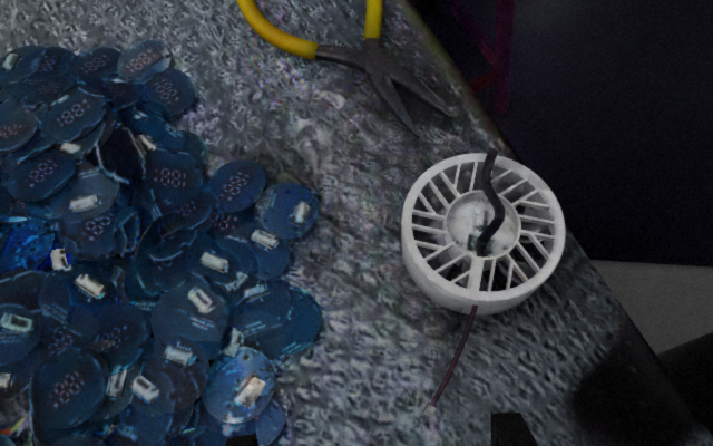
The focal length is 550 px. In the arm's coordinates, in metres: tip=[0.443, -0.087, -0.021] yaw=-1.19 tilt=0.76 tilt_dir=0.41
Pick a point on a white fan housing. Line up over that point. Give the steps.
White fan housing: pixel (448, 206)
Spot straight below the gripper: (377, 445)
Offset right in the image ≈ 0.045 m
Offset up in the image ≈ 0.101 m
Image right, in the arm's axes = (cos(yaw), sin(yaw)) = (cos(-1.19), sin(-1.19)) = (0.372, -0.928)
Image up, in the arm's axes = (-sin(yaw), cos(yaw)) = (0.928, 0.372)
Move = offset right × image right + offset up × image up = 0.045 × (0.372, -0.928) + 0.101 × (0.928, 0.372) = (0.110, -0.004) m
Target = tip + move = (0.443, -0.087) + (0.110, -0.004) = (0.553, -0.091) m
Distance to move = √(0.110² + (-0.004)²) = 0.110 m
Lined up before the move (within 0.02 m)? 0.110 ≥ 0.02, so no
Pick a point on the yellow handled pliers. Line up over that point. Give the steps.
Yellow handled pliers: pixel (384, 65)
Spot straight below the gripper: (377, 445)
Offset right in the image ≈ 0.025 m
Offset up in the image ≈ 0.201 m
Image right, in the arm's axes = (cos(yaw), sin(yaw)) = (cos(-1.19), sin(-1.19)) = (0.372, -0.928)
Image up, in the arm's axes = (-sin(yaw), cos(yaw)) = (0.928, 0.372)
Move = offset right × image right + offset up × image up = 0.025 × (0.372, -0.928) + 0.201 × (0.928, 0.372) = (0.196, 0.052) m
Target = tip + move = (0.443, -0.087) + (0.196, 0.052) = (0.639, -0.035) m
Distance to move = √(0.196² + 0.052²) = 0.203 m
Lined up before the move (within 0.02 m)? 0.203 ≥ 0.02, so no
